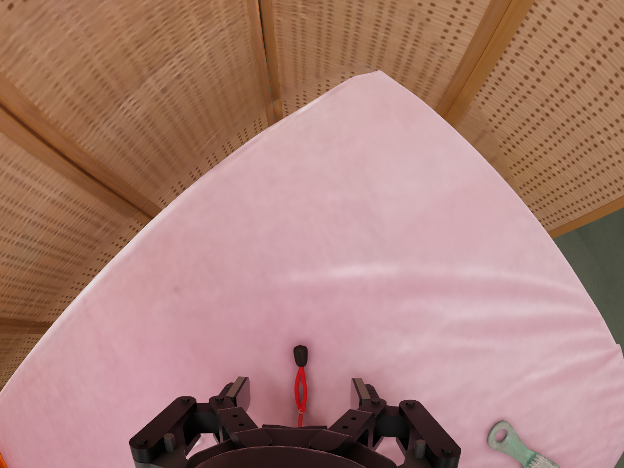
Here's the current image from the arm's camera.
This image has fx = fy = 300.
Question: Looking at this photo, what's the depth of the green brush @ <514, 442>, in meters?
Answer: Somewhere near 0.217 meters.

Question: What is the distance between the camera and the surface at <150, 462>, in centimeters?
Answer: Maybe 8.7 centimeters.

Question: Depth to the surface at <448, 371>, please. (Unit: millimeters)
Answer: Close to 246 millimeters.

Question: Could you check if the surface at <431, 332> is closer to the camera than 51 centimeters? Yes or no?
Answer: yes

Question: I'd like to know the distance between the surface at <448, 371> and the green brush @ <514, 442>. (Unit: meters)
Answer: I'd say 0.130 meters.

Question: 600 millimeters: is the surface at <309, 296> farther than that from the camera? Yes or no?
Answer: no

